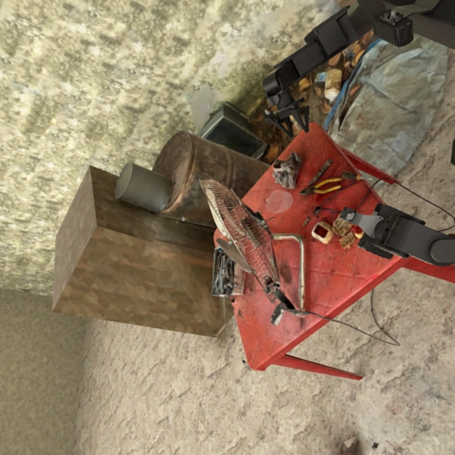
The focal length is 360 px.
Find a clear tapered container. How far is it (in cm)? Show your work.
Location: (273, 205)
Edges: (266, 201), (293, 201)
Span in the image = 293 − 266 = 27 px
Physical span ≈ 10.5 cm
Distance from the camera = focal length × physical span / span in the image = 360 × 10.5 / 27 = 140.0 cm
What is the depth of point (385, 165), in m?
1.808
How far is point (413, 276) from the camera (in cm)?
155.7
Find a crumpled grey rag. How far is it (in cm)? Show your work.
Location: (291, 167)
Edges: (281, 184), (289, 155)
Span in the image = √((289 − 281)² + (184 − 155)²) = 30 px
Physical span ≈ 11.9 cm
Distance from the camera = focal length × physical span / span in the image = 360 × 11.9 / 30 = 142.8 cm
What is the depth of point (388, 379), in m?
1.507
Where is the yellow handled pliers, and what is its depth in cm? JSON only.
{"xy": [304, 192], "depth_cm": 130.5}
